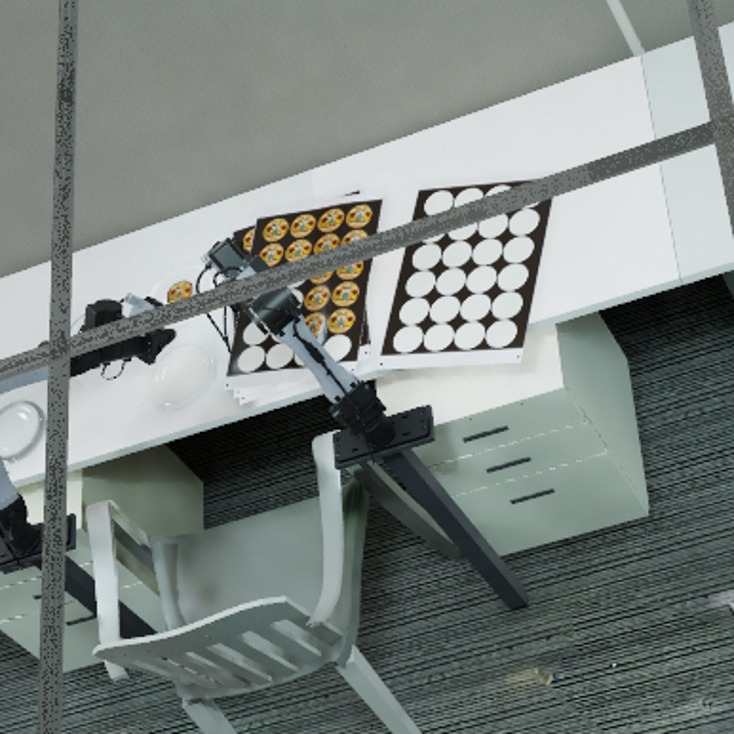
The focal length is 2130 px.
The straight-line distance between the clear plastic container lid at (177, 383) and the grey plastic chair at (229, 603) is 1.6ft.
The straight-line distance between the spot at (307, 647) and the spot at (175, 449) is 4.1ft.
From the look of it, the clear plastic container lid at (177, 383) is 14.7ft from the camera.
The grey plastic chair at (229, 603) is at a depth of 14.8ft.
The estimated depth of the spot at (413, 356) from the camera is 13.9ft.
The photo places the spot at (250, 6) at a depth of 13.9ft.
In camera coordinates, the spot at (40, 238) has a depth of 15.7ft.
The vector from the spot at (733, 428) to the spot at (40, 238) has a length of 5.2ft.
